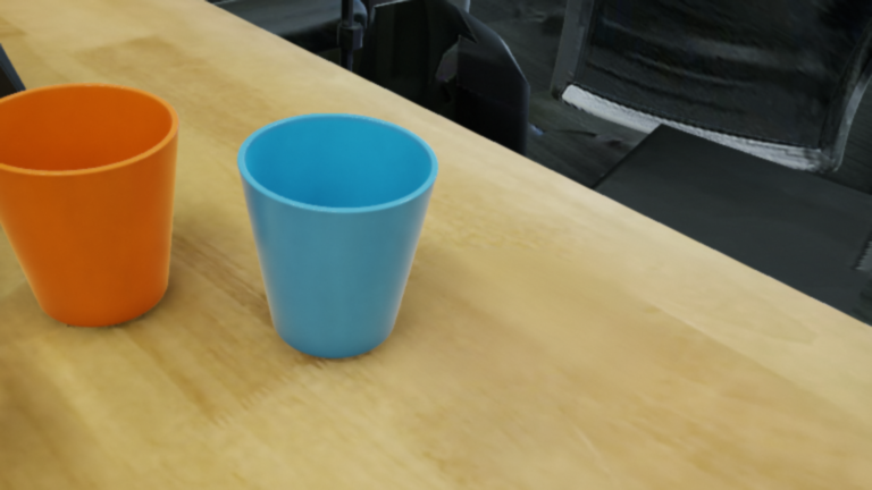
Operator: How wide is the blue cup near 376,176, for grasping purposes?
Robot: 68 mm
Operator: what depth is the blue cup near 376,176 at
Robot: 349 mm
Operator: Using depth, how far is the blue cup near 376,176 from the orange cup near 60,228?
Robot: 127 mm
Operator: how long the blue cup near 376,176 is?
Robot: 102 mm
